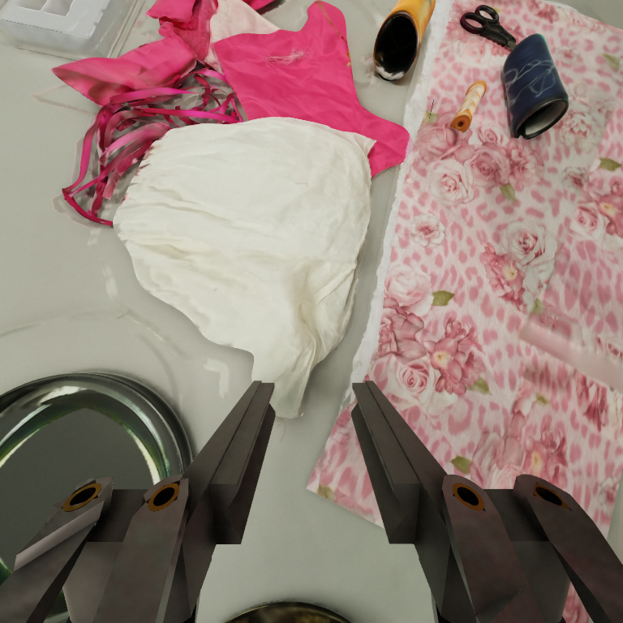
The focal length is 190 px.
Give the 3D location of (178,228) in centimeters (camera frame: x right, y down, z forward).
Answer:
(-10.7, -6.7, 15.3)

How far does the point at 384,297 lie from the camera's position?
18.8cm

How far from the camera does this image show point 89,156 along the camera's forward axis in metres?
0.195

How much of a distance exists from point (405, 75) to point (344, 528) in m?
0.494

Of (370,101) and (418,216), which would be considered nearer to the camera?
(418,216)

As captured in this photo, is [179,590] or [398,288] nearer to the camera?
[179,590]

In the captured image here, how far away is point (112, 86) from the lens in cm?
20.0

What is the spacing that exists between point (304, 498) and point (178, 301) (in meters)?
0.194

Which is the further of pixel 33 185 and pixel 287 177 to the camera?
pixel 33 185

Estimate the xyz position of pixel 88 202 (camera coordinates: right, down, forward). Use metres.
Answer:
(-0.228, -0.111, 0.193)

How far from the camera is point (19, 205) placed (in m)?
0.190

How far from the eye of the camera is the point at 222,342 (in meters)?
0.149

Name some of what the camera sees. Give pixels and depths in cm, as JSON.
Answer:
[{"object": "large orange cylinder", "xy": [408, 14], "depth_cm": 18.9}, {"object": "dark navy cylinder", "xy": [532, 62], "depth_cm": 20.6}, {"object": "black handled scissors", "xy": [492, 32], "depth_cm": 24.3}, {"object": "white cloth", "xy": [217, 246], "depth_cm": 15.1}]

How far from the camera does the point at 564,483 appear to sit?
0.169 meters

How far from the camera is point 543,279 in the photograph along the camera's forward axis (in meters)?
0.199

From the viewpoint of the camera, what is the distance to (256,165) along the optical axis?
0.158 m

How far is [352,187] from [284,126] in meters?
0.087

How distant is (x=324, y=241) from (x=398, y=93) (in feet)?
0.794
